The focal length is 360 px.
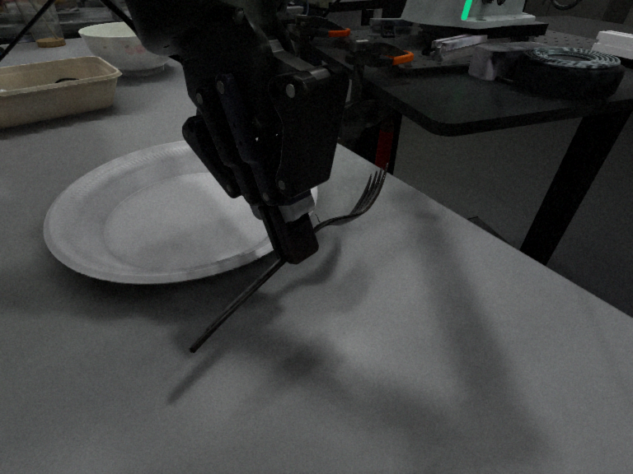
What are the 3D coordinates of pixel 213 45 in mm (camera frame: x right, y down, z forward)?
(-49, -91, 169)

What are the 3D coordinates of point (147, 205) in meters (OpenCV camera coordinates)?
(-0.163, -0.031, 0.344)

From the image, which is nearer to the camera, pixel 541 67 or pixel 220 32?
pixel 220 32

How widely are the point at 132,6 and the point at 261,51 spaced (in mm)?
61

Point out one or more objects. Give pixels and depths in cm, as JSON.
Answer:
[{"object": "black plastic fork", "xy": [277, 266], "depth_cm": 20.5}]

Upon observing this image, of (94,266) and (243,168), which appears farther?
(94,266)

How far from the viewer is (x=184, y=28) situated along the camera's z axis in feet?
0.501

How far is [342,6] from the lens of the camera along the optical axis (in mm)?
1524

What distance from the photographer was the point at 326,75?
0.481 ft

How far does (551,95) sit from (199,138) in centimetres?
43.7

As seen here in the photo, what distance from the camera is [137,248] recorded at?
0.293m

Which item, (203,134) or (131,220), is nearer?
(203,134)

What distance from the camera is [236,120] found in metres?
0.173

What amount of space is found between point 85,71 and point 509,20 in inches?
27.74

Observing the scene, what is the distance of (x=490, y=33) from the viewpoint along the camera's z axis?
1.854 feet

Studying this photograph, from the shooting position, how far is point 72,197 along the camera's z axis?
0.312 m

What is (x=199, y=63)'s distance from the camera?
185 millimetres

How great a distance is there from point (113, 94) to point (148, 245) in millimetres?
381
